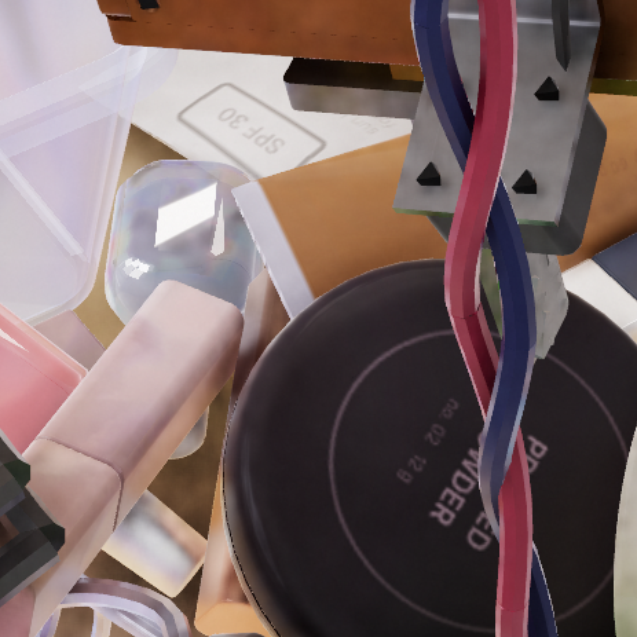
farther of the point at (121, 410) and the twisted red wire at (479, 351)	point at (121, 410)
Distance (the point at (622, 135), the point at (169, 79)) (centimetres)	11
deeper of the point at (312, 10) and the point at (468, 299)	point at (312, 10)
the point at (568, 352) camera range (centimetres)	76
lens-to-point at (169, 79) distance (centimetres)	85
